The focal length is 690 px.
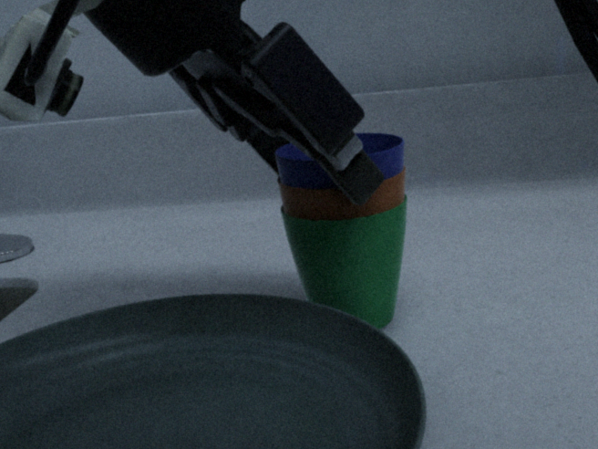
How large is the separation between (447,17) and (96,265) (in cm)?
41.4

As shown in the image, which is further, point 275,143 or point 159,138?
point 159,138

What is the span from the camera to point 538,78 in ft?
2.269

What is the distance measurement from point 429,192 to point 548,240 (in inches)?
7.43

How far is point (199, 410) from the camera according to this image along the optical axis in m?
0.347

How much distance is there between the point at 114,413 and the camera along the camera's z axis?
352 millimetres

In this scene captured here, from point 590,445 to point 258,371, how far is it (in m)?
0.171

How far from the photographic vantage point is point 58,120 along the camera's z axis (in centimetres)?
78.5

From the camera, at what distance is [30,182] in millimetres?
800

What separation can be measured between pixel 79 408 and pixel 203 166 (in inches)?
16.96

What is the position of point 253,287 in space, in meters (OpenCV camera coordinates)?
(-0.034, 0.047, 0.517)

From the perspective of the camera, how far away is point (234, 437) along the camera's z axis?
32.1 centimetres

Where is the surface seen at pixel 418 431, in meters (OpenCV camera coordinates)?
(0.045, 0.078, 0.260)

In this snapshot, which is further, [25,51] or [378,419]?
[378,419]

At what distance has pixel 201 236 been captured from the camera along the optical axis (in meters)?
0.655

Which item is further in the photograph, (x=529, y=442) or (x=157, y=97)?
(x=157, y=97)

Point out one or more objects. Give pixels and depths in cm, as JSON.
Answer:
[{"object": "green cup", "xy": [366, 274], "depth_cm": 40.1}]

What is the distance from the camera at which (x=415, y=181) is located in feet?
2.408
